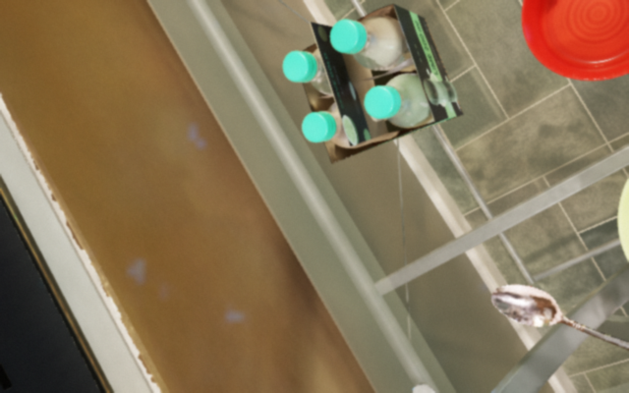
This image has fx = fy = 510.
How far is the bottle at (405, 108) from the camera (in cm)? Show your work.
Actual size: about 4.7 cm
Endpoints: (395, 76), (412, 127)
Size in pixels = sqrt((412 - 395)^2 + (127 - 76)^2) = 54 px
Distance from the camera = focal length * actual size / size in pixels = 510 * 4.7 / 54 = 44.4 cm
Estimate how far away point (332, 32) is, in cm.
40.7
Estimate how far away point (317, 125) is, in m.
0.43
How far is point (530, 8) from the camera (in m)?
0.46
